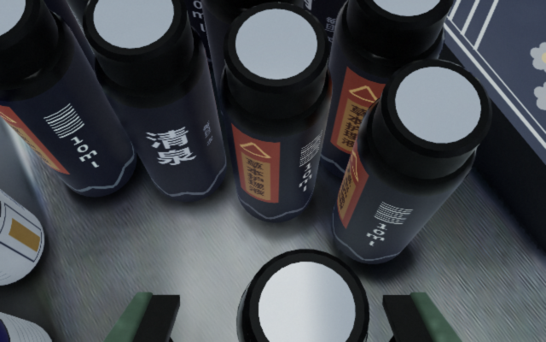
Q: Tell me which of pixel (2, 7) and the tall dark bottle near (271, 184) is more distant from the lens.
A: tall dark bottle near (271, 184)
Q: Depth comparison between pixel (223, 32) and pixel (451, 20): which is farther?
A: pixel (451, 20)
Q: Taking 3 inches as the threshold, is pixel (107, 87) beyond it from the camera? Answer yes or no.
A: yes
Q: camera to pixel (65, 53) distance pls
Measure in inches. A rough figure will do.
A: 7
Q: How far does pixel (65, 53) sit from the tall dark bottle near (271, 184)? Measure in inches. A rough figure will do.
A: 3
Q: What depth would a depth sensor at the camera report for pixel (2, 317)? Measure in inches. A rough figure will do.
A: 8
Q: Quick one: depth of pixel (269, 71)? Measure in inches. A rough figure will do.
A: 6
